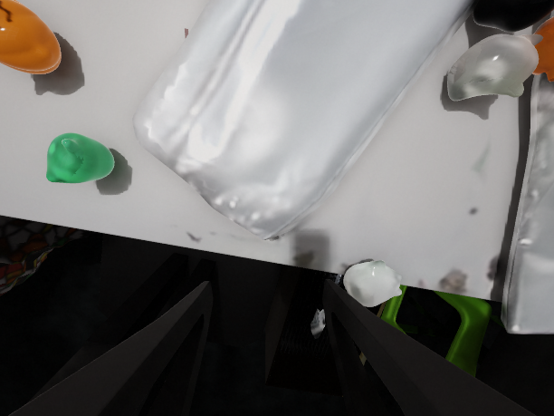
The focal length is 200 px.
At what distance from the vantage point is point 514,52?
11.9 centimetres

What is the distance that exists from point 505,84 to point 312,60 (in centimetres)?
12.0

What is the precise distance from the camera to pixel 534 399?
438 millimetres

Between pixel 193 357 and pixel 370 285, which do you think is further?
pixel 370 285

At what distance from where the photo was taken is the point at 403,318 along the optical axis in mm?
1101

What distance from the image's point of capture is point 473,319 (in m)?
0.467

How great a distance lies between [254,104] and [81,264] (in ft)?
4.102

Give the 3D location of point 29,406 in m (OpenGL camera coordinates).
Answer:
(-0.047, -0.038, -0.038)

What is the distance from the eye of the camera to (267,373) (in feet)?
1.962

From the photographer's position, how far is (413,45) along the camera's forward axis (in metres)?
0.123

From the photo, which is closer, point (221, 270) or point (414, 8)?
point (414, 8)

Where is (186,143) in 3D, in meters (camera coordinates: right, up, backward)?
(-0.057, 0.040, -0.128)

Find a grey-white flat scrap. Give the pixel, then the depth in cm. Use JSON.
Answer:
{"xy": [318, 324], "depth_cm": 56.3}

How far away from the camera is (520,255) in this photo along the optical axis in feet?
0.552

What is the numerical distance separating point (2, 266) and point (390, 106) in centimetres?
107.2

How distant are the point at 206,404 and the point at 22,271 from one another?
1144mm

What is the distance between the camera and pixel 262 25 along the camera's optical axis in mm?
123

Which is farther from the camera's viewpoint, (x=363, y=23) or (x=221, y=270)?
(x=221, y=270)
